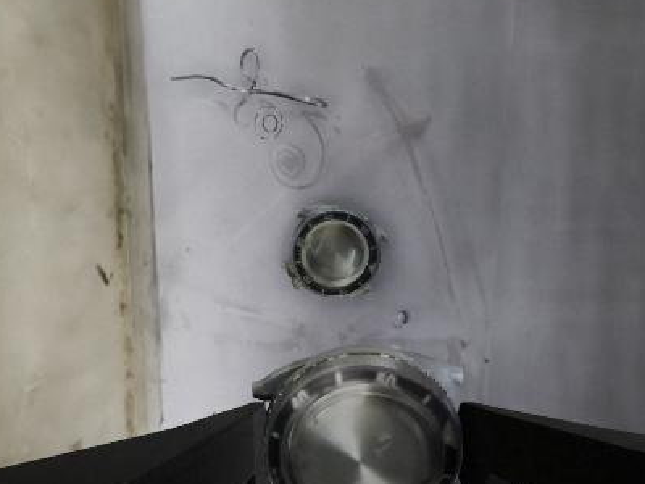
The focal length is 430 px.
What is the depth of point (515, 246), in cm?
19.5
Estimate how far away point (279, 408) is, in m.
0.080
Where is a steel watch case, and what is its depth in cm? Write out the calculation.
Location: (374, 412)
Edge pixels: (264, 442), (462, 442)
Size in the image = 462 - 264 = 198 px
True size ≈ 3.7 cm
Distance = focal length · true size / size in the image = 430 · 3.7 / 198 = 8.0 cm
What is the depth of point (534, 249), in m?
0.195
